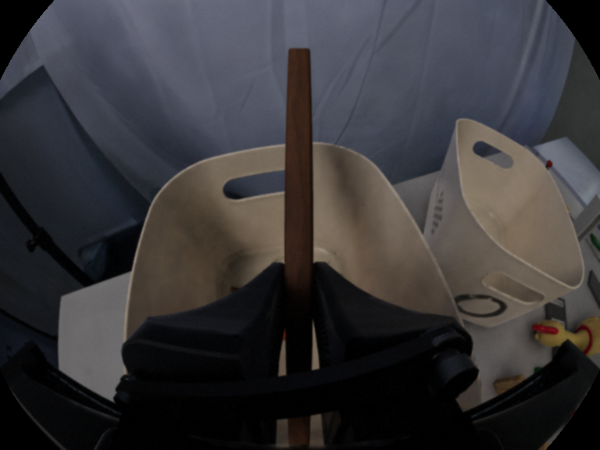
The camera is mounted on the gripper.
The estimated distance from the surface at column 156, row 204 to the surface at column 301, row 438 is 17.7 centimetres.
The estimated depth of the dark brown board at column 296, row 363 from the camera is 7.5 centimetres.
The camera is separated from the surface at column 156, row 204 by 15.2 centimetres.
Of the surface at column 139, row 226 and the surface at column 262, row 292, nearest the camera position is the surface at column 262, row 292.
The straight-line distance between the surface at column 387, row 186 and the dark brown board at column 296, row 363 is 13.0 centimetres.
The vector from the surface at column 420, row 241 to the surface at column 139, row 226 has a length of 61.7 centimetres.
